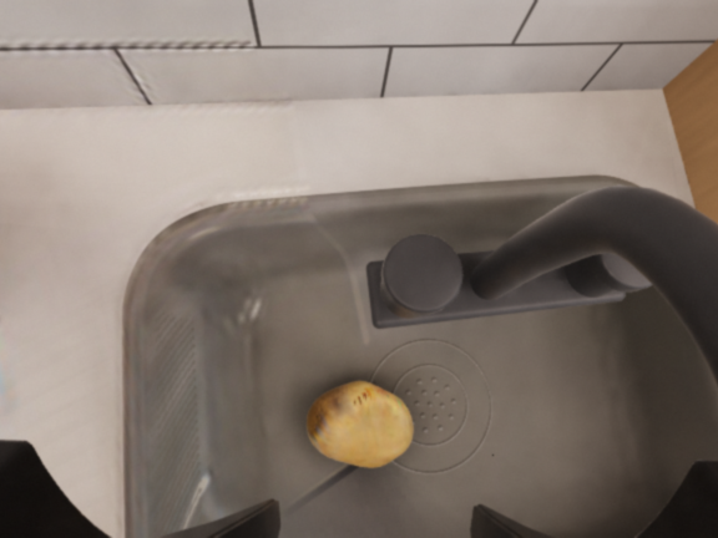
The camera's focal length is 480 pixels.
the yellow potato - width	4.8 cm
